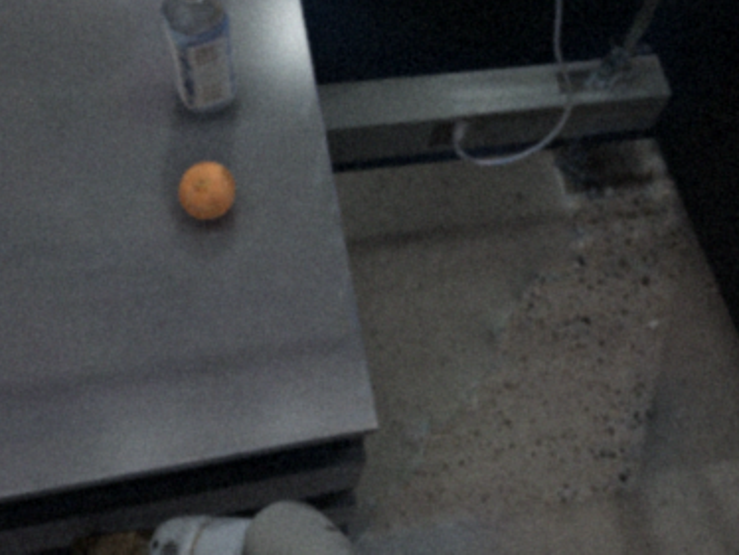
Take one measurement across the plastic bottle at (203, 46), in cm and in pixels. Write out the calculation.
Physical span ≈ 6.1 cm
Edges: (170, 54), (230, 41)
Span in the image = √((230 - 170)² + (54 - 41)²) = 61 px
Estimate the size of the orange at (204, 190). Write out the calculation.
Physical span ≈ 5.6 cm
Edges: (177, 190), (235, 190)
Span in the image = 235 - 177 = 58 px
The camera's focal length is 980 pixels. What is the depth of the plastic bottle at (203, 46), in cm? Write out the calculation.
Depth = focal length × physical span / span in the image = 980 × 6.1 / 61 = 98.0 cm
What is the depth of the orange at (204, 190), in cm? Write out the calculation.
Depth = focal length × physical span / span in the image = 980 × 5.6 / 58 = 94.6 cm
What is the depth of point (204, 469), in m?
1.066
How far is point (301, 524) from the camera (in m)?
0.865
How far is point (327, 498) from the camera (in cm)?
128.6
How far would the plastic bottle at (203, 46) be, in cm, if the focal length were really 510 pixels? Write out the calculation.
Depth = focal length × physical span / span in the image = 510 × 6.1 / 61 = 51.0 cm
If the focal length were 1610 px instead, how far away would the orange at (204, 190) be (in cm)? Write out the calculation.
Depth = focal length × physical span / span in the image = 1610 × 5.6 / 58 = 155.4 cm
